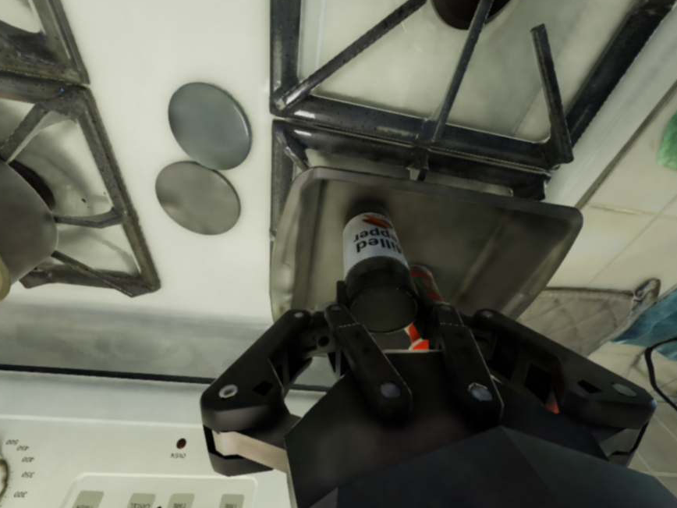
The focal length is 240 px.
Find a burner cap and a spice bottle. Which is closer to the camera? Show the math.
Burner cap: at (194, 205), depth: about 24.3 cm
Spice bottle: at (364, 239), depth: about 16.8 cm
Comparison: 16.8 < 24.3
Closer: spice bottle
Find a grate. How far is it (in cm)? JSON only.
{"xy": [290, 140], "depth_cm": 19.7}
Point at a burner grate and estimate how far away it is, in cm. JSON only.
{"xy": [293, 97], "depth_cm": 16.9}
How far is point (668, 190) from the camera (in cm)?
23.1
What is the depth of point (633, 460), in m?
0.386
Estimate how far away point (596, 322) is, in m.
0.325
